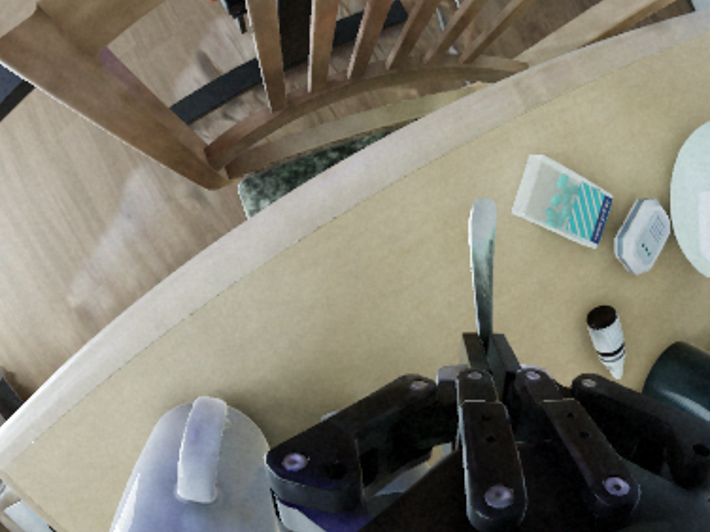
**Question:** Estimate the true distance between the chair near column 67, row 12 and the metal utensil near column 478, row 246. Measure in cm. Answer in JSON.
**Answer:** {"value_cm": 20.3}

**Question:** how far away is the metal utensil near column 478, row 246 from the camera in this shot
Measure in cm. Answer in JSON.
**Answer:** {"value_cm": 15.6}

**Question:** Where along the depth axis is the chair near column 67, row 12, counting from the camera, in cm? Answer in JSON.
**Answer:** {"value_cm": 11.1}

